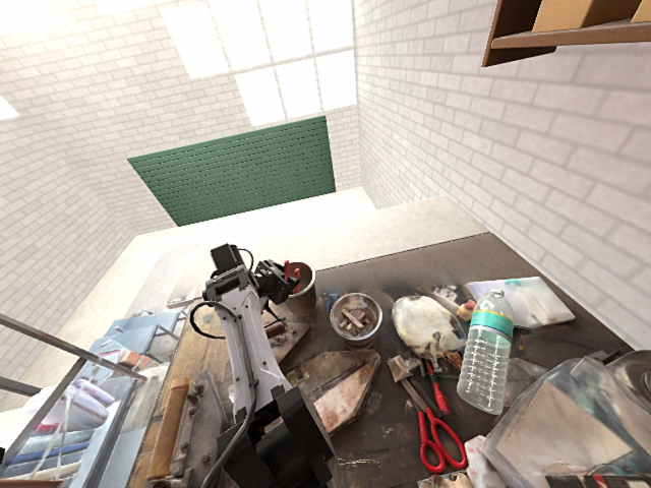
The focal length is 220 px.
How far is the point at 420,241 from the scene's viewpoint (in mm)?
892

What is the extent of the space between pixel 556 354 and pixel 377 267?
1.623ft

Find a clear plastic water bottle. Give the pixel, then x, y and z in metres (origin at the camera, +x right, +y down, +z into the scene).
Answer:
(494, 340), at (0.374, 0.212, 0.484)

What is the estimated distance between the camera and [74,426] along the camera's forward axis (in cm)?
117.2

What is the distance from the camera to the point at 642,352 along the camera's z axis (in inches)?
17.29

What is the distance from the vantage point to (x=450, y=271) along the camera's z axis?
2.493ft

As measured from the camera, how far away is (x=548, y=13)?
604mm

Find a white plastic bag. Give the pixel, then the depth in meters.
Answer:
(428, 327), 0.551 meters

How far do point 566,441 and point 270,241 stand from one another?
1.025 m

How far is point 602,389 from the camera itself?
39.3 cm

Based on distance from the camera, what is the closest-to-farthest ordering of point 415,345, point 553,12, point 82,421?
point 415,345 → point 553,12 → point 82,421

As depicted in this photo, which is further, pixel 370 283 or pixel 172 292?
pixel 172 292

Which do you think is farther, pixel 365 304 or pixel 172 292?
pixel 172 292

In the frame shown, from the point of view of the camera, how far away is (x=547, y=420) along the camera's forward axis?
1.349ft

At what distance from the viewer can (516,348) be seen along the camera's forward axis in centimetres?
55.6

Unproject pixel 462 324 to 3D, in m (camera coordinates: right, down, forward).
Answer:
(0.388, 0.230, 0.622)

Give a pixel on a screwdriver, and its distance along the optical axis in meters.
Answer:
(445,411), 0.473 meters

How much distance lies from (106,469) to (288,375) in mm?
1447

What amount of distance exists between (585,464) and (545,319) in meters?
0.283

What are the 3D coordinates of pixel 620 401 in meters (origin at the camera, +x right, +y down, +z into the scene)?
(0.507, 0.269, 0.376)
